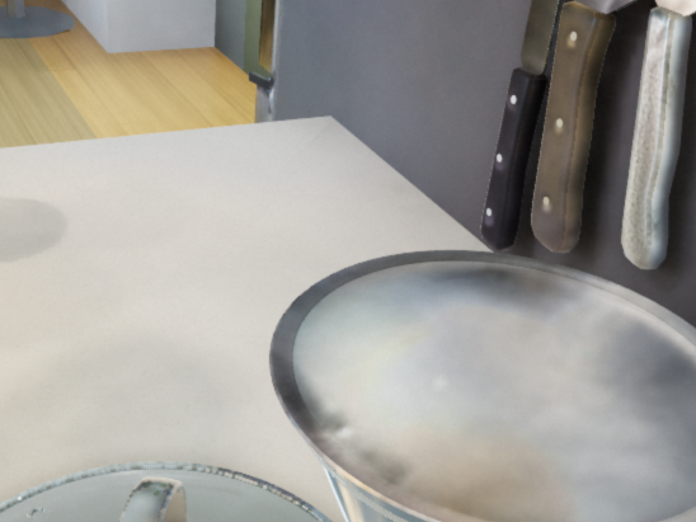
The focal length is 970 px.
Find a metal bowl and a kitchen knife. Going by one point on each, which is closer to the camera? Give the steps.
Metal bowl: pixel (630, 459), depth ≈ 32.3 cm
Kitchen knife: pixel (509, 193), depth ≈ 55.7 cm
Comparison: 32.3 < 55.7
Answer: metal bowl
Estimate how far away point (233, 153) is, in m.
0.722
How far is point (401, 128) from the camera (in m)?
0.704
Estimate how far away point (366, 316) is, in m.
0.383
